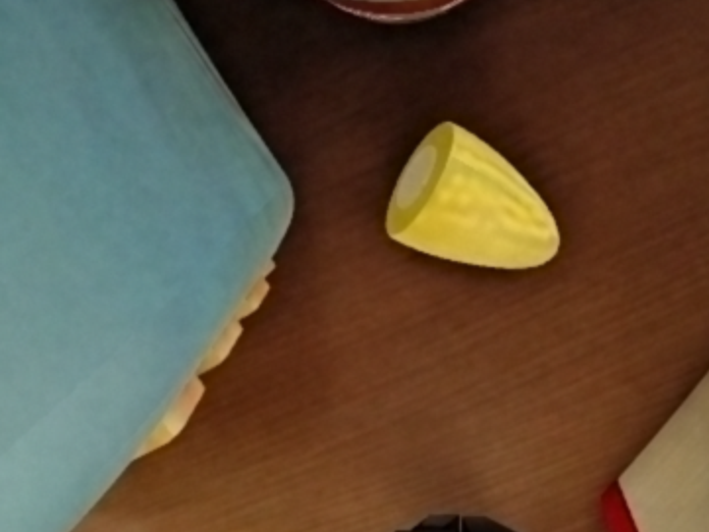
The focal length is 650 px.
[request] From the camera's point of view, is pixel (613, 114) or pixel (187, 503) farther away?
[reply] pixel (187, 503)
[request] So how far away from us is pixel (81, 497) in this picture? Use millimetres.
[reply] 53 millimetres
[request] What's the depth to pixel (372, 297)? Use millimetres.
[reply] 180 millimetres
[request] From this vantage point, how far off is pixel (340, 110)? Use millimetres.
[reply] 165 millimetres
